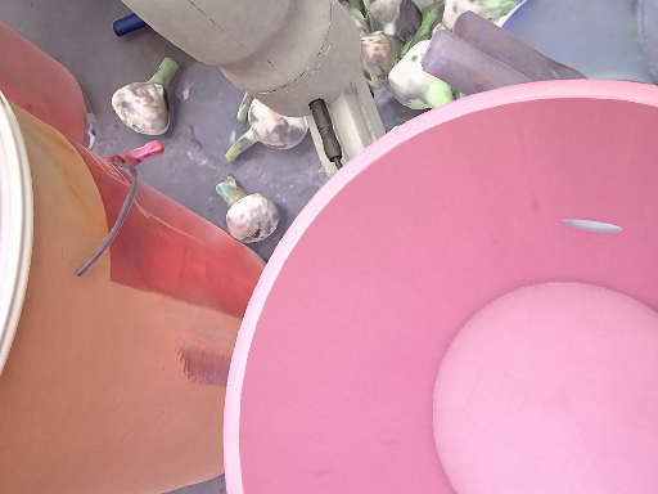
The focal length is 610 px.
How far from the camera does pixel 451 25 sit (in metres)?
0.535

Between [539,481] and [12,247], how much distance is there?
40.7cm

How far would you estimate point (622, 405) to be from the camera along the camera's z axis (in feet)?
1.522

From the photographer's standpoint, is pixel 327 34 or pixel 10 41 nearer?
pixel 327 34

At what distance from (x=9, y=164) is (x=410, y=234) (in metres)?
0.227

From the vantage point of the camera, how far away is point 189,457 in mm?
479

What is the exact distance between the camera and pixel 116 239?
14.47 inches

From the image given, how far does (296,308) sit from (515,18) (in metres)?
0.268

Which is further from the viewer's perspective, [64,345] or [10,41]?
[10,41]

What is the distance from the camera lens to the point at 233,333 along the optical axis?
478 mm

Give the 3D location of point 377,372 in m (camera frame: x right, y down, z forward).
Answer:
(0.034, 0.089, 0.433)

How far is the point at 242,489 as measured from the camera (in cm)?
29.6

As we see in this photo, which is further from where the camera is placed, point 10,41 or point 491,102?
point 10,41

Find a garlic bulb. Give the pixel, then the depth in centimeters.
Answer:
(131, 102), 68.1 centimeters

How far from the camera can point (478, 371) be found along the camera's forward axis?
0.513 m

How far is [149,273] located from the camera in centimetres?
39.0

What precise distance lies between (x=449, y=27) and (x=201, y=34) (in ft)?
0.925

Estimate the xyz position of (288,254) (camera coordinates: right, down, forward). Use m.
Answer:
(-0.021, 0.004, 0.319)
